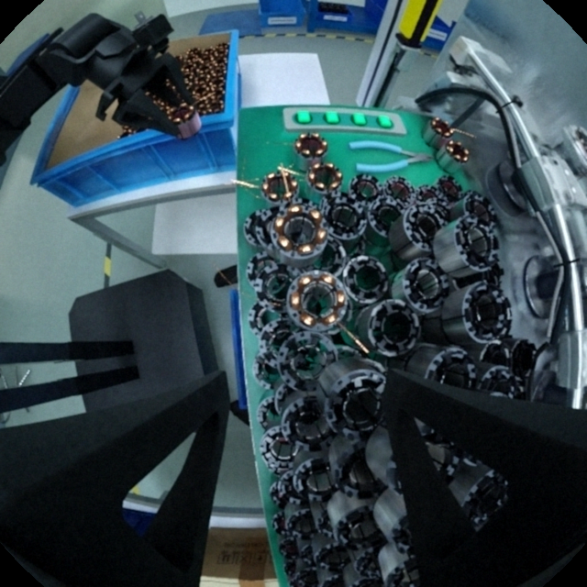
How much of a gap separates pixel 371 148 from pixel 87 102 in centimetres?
72.4

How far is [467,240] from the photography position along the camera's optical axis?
134 millimetres

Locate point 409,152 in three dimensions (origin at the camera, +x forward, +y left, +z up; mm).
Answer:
(285, -149, 180)

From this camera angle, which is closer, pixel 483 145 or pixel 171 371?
pixel 483 145

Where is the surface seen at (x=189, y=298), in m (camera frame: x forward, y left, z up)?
(0.897, 0.371, -0.018)

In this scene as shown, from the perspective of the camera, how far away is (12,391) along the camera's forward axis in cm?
28.5

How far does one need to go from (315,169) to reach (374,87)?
26.4 cm

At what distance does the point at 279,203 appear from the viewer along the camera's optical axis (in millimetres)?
240

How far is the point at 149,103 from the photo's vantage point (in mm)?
197

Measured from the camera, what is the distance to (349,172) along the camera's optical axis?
28.0 centimetres

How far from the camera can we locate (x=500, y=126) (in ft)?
1.056

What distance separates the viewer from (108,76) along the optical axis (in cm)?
16.0

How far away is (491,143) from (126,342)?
1151 mm

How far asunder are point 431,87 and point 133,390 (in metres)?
1.174

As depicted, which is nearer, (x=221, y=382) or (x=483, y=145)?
(x=221, y=382)

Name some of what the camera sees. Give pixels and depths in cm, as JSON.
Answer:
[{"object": "yellow bar", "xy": [415, 20], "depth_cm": 16.1}, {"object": "copper wound stator", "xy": [321, 279], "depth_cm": 15.9}, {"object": "blue crate", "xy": [85, 177], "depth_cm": 40.4}]

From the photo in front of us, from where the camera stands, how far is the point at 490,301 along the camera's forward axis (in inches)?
5.25

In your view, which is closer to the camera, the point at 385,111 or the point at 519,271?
the point at 519,271
